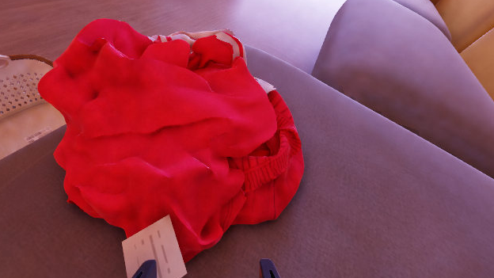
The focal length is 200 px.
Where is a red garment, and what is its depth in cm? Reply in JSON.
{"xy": [174, 202], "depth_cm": 12.8}
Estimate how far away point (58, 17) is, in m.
0.812
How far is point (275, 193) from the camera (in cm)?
18.5
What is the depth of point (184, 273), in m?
0.111
